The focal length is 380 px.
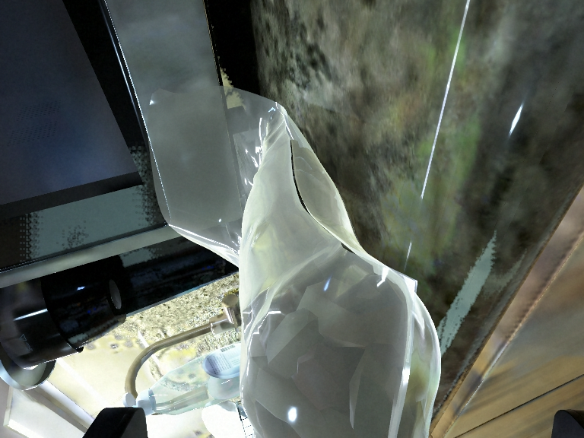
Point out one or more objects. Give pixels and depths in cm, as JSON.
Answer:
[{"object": "clear plastic bottle", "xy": [221, 372], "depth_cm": 55.0}]

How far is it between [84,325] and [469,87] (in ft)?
1.50

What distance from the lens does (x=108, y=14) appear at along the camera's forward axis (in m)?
0.17

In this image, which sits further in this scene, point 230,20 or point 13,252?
point 230,20

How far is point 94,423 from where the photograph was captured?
70 millimetres

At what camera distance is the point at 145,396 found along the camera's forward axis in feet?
1.78

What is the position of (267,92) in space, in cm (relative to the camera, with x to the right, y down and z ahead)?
(-1.6, -8.0, 23.8)

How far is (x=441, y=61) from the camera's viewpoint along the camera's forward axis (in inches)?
3.33

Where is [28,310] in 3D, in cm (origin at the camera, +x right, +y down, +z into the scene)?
(-28.0, 9.7, 40.0)

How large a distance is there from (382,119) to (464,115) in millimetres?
34

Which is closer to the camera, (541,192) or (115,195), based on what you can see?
(541,192)

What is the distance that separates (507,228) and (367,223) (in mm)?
61

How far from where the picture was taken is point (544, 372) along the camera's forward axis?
15.15 inches

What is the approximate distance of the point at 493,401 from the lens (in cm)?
38.5

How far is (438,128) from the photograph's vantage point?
93 mm

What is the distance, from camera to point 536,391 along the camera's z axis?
0.44 metres

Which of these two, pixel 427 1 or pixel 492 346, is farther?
pixel 492 346

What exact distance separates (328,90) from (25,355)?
0.45 metres
